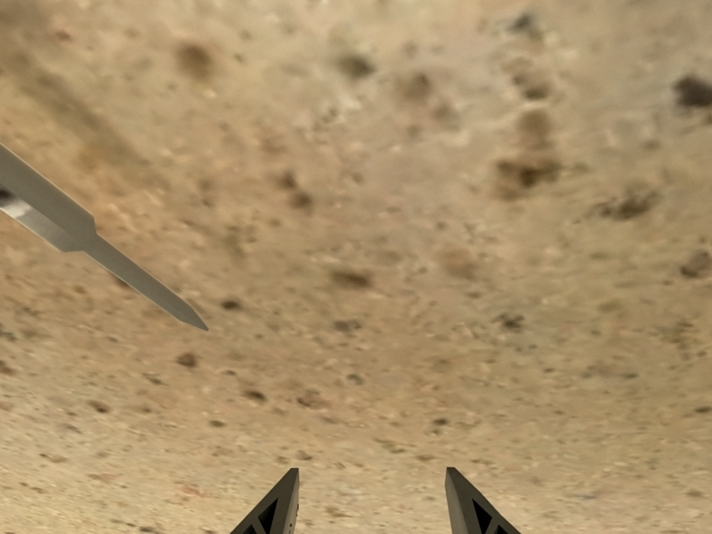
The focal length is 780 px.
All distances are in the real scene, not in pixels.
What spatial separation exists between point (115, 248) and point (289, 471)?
2.09 inches

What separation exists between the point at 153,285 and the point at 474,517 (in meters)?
0.075

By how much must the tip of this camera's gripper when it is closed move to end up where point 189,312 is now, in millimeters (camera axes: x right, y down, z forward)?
(-37, -29, 18)

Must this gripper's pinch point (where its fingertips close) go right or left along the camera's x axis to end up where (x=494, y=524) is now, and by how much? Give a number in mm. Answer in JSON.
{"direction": "right", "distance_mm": 19}

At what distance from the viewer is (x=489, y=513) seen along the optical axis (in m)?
0.130

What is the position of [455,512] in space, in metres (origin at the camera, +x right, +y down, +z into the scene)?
(0.017, 0.043, 0.136)

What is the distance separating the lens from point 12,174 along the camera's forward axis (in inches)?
5.15

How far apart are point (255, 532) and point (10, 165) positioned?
73 mm

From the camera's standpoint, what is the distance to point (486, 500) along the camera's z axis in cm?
13.3

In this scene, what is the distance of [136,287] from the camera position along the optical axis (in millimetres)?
153

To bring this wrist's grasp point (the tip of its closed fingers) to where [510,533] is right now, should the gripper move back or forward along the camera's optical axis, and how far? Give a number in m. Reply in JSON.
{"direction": "back", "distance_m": 0.019}

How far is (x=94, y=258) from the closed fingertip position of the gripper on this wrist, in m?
0.066

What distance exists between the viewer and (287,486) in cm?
13.6

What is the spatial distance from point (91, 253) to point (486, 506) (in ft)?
0.276

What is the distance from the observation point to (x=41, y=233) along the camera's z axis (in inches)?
5.45

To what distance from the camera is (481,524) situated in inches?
5.21

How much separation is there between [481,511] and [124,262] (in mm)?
80

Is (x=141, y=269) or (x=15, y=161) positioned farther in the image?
(x=141, y=269)

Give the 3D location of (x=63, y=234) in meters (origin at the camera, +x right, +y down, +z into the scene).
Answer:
(-0.052, -0.006, 0.139)

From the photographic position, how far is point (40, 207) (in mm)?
135

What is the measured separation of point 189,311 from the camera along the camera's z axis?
6.36 inches

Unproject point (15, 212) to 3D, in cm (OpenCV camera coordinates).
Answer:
(-5.8, -0.9, 13.4)

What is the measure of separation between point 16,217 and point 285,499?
0.067 m
